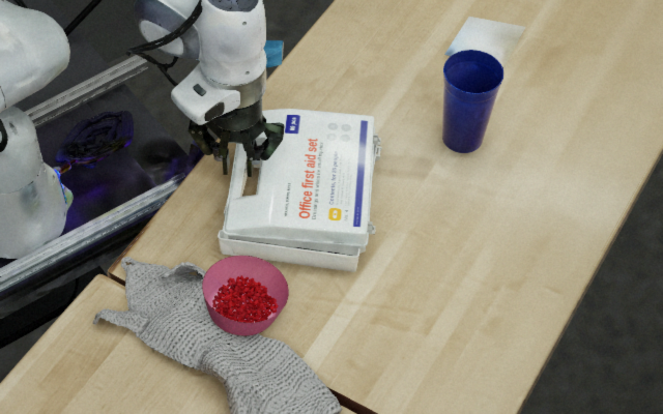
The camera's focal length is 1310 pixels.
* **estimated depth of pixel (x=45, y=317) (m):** 2.77
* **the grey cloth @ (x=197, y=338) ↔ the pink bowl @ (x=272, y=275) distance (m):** 0.14
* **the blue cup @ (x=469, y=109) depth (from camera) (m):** 1.93
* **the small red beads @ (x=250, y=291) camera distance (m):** 1.84
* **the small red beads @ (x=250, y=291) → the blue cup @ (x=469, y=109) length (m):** 0.42
